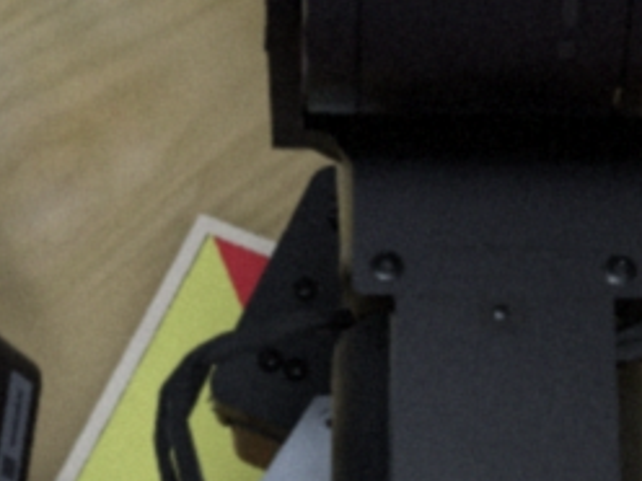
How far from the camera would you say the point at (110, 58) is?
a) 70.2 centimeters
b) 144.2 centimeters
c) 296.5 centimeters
a
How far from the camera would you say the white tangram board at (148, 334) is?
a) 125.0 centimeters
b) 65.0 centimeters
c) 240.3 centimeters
b
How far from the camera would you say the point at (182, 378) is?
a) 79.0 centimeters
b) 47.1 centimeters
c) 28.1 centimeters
b
